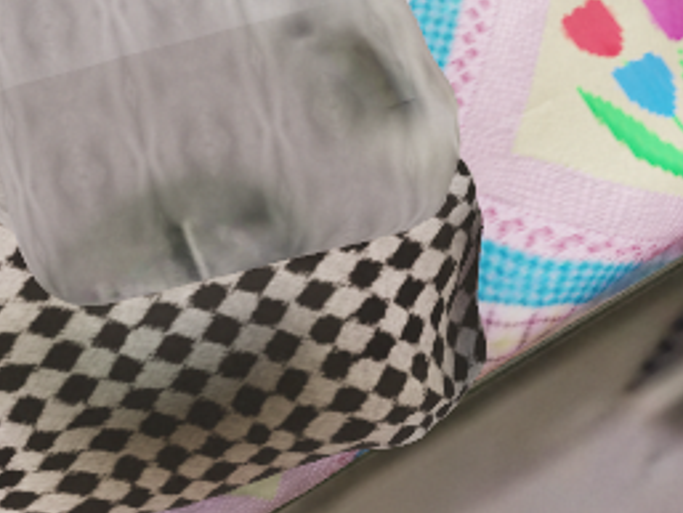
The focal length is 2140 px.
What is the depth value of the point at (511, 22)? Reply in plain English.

I'd say 1.32m.

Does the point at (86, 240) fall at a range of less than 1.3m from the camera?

Yep.

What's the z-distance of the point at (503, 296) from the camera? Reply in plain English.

It's about 1.29m away.

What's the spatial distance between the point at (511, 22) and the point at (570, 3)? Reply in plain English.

Roughly 0.04m.

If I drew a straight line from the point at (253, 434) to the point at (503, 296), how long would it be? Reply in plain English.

It comes to 0.18m.

